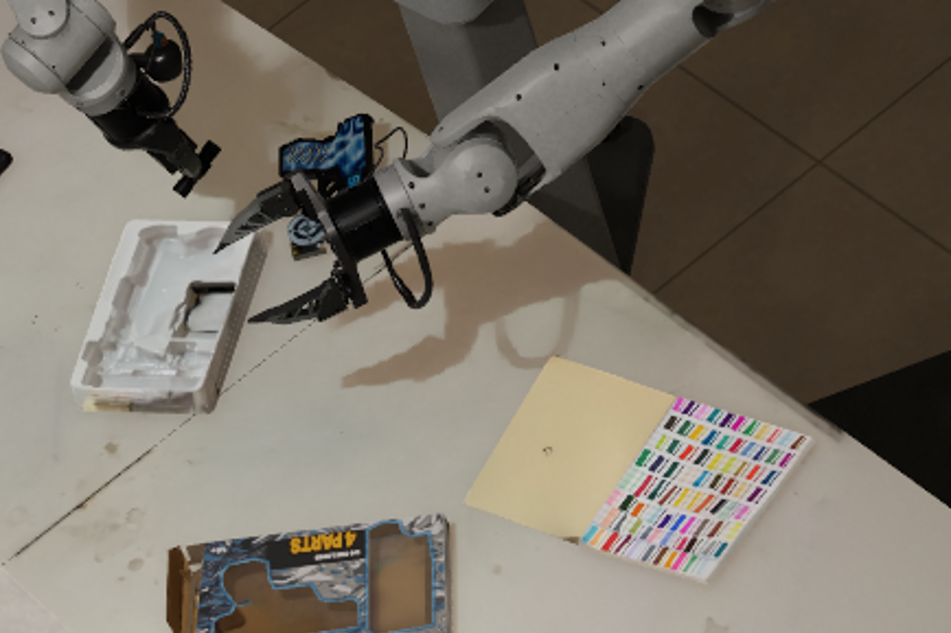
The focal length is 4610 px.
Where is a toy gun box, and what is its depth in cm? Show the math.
Position in the image: (235, 607)
Opposite edges: (166, 621), (451, 583)
Span in pixels = sqrt((451 - 166)^2 + (621 - 583)^2) = 288 px
True span ≈ 29.1 cm
Distance from the camera = focal length * true span / span in pixels = 4610 * 29.1 / 288 = 465.8 cm
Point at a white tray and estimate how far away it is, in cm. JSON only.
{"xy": [163, 281], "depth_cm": 488.8}
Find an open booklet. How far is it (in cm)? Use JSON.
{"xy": [675, 518], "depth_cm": 450.3}
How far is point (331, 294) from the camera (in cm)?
448.8
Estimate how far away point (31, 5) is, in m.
4.52
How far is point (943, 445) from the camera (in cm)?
540.3
